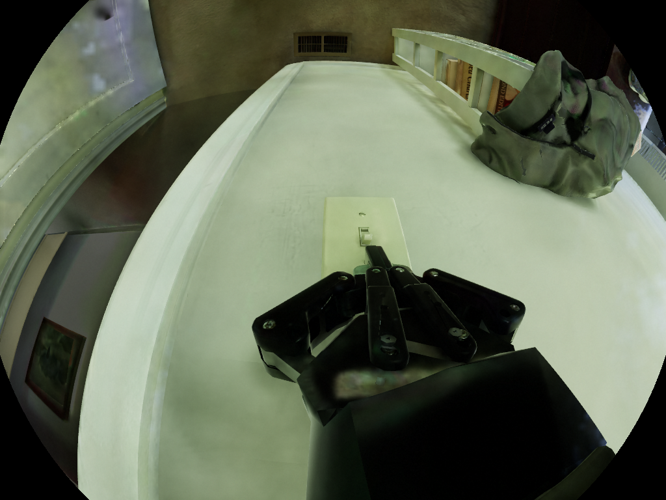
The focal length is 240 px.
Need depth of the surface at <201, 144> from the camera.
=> 128 centimetres
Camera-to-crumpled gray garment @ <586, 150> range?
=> 22 centimetres
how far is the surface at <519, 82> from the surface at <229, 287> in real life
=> 49 centimetres
